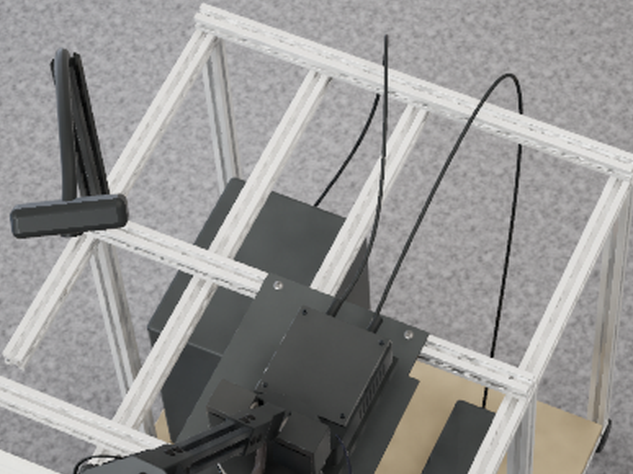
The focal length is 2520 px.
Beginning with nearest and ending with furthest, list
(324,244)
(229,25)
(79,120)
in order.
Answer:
(79,120) → (229,25) → (324,244)

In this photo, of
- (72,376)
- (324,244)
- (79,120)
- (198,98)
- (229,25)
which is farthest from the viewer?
(198,98)

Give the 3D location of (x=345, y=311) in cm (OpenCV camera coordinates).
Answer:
(2.7, 6.8, 229.6)

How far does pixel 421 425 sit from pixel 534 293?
27.4 centimetres

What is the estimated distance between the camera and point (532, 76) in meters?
3.16

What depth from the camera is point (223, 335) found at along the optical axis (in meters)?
2.58

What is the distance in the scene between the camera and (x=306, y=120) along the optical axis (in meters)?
2.45

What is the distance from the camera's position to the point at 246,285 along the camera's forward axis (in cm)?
231.9

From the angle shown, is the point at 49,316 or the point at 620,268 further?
the point at 620,268

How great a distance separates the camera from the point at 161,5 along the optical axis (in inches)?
127.87

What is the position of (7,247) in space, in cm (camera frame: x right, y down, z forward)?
(-37.6, 1.3, 306.5)

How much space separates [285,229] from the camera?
2.65 meters

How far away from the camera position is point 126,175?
94.99 inches

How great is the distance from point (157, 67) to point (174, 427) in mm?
601

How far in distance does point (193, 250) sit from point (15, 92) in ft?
2.98

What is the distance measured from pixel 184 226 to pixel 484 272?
0.37 metres

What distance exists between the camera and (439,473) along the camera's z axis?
274.0 cm

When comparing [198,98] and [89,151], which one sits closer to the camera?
[89,151]

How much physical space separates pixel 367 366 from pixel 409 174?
925 mm

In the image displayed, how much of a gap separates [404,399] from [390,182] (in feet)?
0.82

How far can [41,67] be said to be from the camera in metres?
3.21

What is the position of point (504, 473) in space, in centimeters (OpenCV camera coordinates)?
(20.8, 26.1, 277.6)

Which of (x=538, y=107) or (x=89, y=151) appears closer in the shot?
(x=89, y=151)
